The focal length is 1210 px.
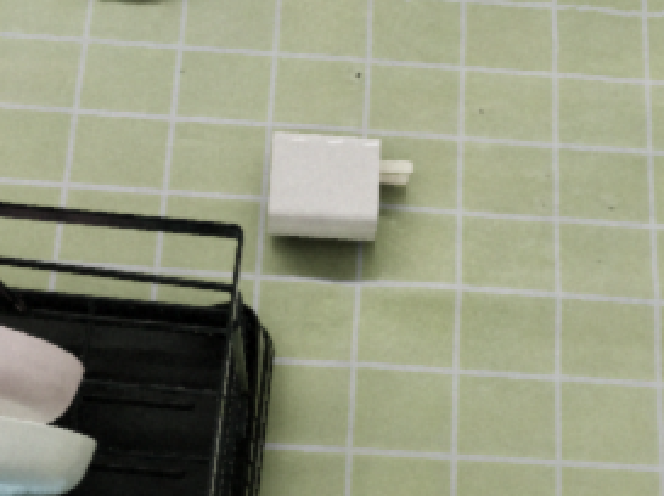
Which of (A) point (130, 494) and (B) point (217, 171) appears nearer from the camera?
(A) point (130, 494)

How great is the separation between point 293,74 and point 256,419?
17.9 cm

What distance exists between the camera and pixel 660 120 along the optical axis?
1.998 feet

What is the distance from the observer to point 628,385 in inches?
22.10

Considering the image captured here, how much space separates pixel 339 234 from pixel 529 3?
167 mm

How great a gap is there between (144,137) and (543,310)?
0.685 feet

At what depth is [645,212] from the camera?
0.59 m

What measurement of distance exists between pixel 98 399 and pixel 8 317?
57mm

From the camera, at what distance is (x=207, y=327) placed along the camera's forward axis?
0.52 m

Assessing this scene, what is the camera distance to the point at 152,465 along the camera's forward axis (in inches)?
20.63

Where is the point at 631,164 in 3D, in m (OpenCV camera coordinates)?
(0.148, -0.042, 0.599)

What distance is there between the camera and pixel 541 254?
1.905 feet

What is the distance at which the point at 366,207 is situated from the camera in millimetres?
553

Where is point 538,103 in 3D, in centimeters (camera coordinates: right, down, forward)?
(10.4, -7.3, 60.8)

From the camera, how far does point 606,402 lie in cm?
55.8
